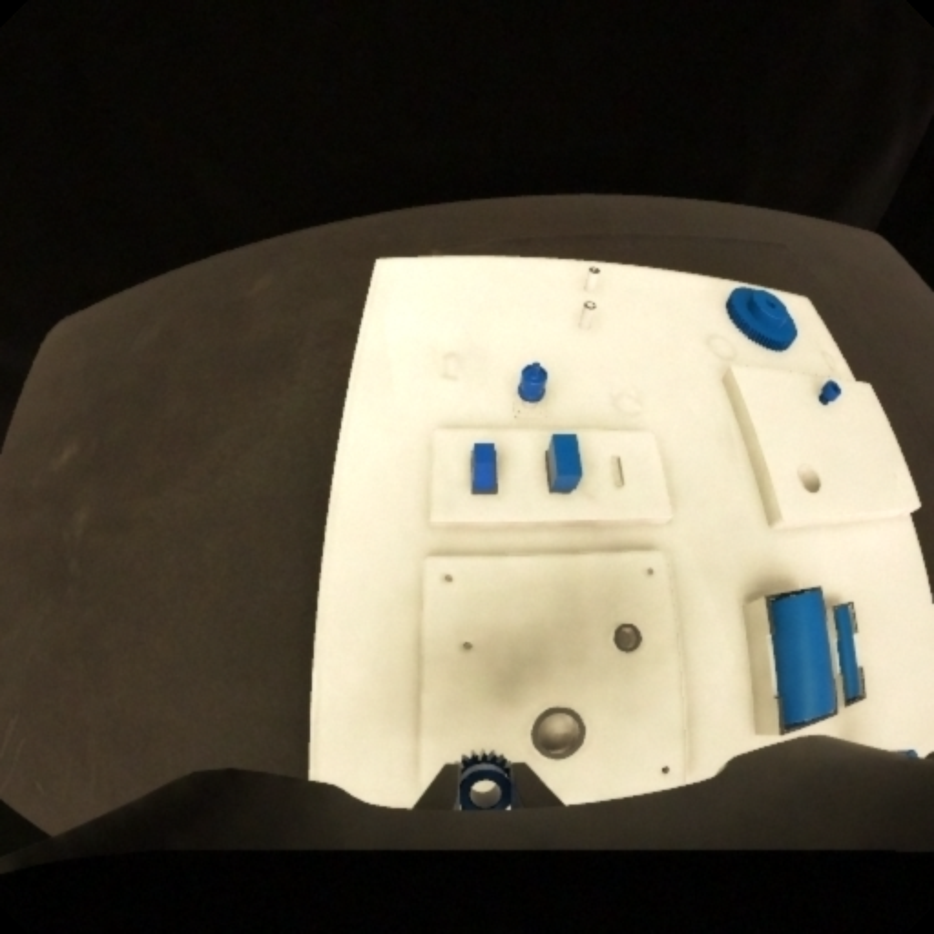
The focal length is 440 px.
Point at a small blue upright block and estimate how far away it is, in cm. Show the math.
Position in the image: (478, 455)
Opposite edges: (483, 443), (483, 490)
Apparent size = 490 − 443 = 47 px
Physical size ≈ 2.1 cm
Depth = focal length × physical size ÷ apparent size = 440 × 2.1 ÷ 47 = 19.7 cm
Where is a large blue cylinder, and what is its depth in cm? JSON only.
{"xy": [803, 681], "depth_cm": 13.6}
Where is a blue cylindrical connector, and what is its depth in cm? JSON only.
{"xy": [529, 393], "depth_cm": 21.8}
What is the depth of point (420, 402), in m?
0.237
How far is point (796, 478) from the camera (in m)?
0.199
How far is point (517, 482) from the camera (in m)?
0.205
